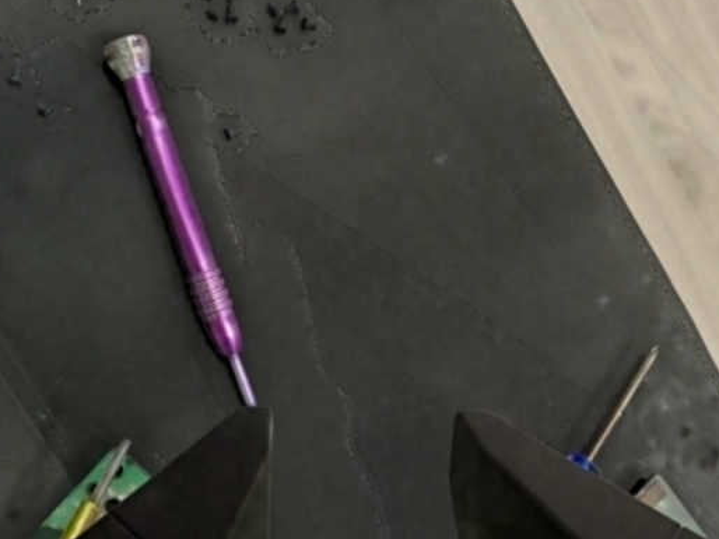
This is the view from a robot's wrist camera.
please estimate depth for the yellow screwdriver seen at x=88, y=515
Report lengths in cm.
22.6 centimeters.

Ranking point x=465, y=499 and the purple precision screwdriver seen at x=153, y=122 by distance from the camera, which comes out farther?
The purple precision screwdriver seen at x=153, y=122.

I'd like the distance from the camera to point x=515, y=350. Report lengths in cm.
30.3 centimeters.

